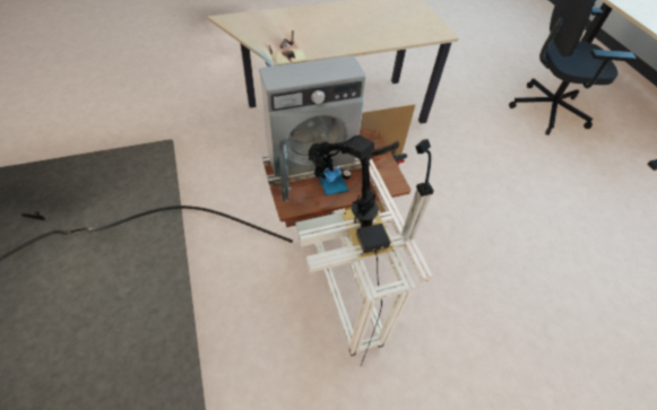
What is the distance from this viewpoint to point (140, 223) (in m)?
2.445

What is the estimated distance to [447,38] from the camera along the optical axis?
256.1 centimetres

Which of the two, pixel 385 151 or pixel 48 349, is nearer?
pixel 385 151

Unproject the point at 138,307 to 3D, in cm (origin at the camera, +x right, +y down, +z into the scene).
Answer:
(-100.5, 54.4, 212.0)

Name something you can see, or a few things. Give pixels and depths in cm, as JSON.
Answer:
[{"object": "washing machine", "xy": [320, 95], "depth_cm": 142.7}]

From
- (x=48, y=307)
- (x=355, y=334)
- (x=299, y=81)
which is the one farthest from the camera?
(x=48, y=307)

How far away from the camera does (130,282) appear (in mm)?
2204

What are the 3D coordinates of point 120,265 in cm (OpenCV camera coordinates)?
(-117.3, 34.4, 226.3)

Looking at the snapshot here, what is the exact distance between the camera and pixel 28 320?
2051 mm

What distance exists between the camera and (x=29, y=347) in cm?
197.0

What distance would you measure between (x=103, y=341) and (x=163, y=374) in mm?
366

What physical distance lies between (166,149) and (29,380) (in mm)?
1565

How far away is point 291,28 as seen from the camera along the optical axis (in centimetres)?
254.2

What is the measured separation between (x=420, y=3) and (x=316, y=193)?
74.26 inches

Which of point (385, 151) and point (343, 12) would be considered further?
point (343, 12)

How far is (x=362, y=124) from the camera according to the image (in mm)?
1857

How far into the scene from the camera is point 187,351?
199.3 cm

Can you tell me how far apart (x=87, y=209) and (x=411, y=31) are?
232.6 centimetres
